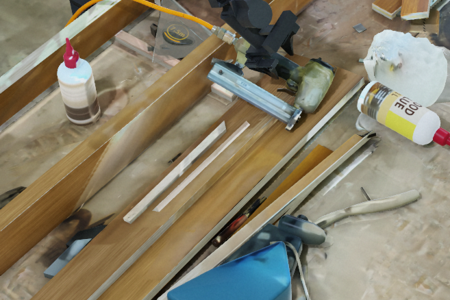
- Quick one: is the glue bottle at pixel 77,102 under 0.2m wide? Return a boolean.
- True
